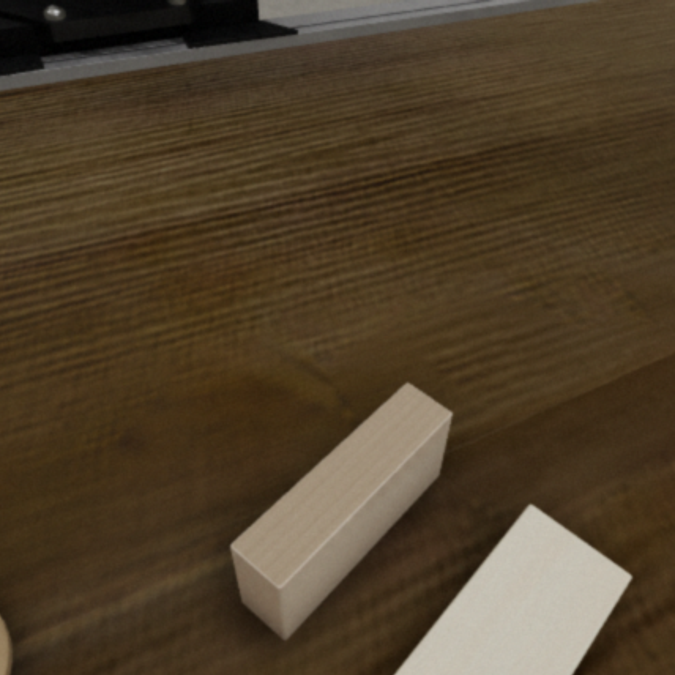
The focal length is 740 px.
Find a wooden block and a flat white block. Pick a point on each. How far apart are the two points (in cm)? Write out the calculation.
Wooden block: at (270, 559), depth ≈ 15.4 cm
Flat white block: at (540, 612), depth ≈ 16.9 cm
Difference in the image plane ≈ 6.1 cm
Depth difference = 16.9 - 15.4 = 1.5 cm
Distance = √(difference in the image plane² + depth difference²) = √(6.1² + 1.5²) = 6.3 cm
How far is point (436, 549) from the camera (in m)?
0.192
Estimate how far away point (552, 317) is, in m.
0.255
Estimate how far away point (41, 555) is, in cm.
17.9
